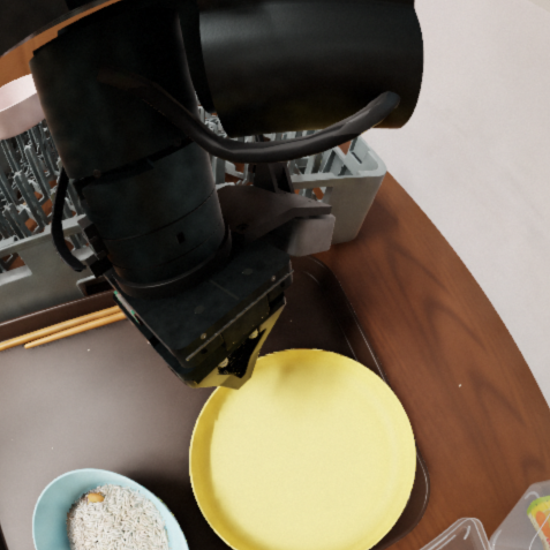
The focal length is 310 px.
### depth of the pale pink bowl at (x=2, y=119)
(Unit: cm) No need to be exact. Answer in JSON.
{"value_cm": 23}

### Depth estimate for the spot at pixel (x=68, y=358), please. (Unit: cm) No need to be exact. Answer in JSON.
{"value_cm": 24}

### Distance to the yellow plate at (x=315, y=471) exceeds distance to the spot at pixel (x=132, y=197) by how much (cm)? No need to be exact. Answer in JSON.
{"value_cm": 12}

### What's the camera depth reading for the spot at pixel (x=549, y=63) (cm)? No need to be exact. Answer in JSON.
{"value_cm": 18}

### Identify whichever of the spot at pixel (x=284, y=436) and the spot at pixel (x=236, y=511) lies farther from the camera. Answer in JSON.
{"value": "spot at pixel (x=284, y=436)"}

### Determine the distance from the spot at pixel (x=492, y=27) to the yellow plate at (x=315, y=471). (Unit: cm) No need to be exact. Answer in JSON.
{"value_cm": 51}

